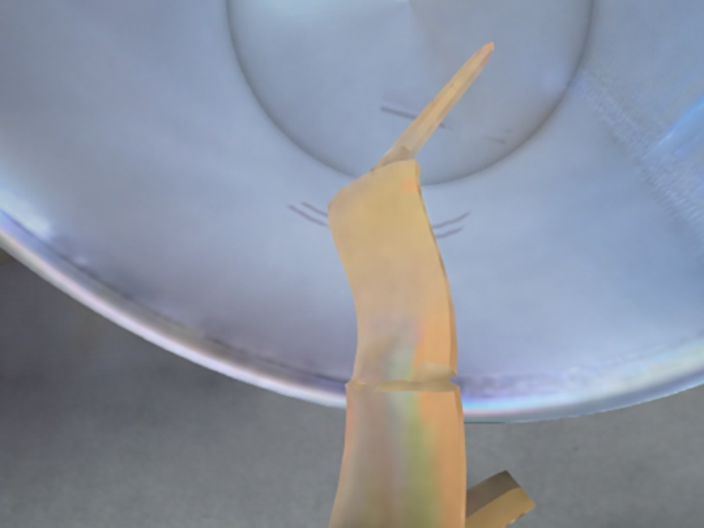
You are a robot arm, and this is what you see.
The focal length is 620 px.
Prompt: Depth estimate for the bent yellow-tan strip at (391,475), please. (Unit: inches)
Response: 3.0

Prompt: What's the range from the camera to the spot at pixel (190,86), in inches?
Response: 13.3

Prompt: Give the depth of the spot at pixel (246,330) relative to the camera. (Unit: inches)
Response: 5.9

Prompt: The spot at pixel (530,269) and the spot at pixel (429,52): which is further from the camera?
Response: spot at pixel (429,52)

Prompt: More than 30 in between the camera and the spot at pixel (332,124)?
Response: no

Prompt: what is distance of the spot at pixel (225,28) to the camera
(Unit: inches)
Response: 17.8

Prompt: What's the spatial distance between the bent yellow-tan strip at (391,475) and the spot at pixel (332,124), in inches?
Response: 16.3

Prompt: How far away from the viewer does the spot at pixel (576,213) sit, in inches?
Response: 10.5

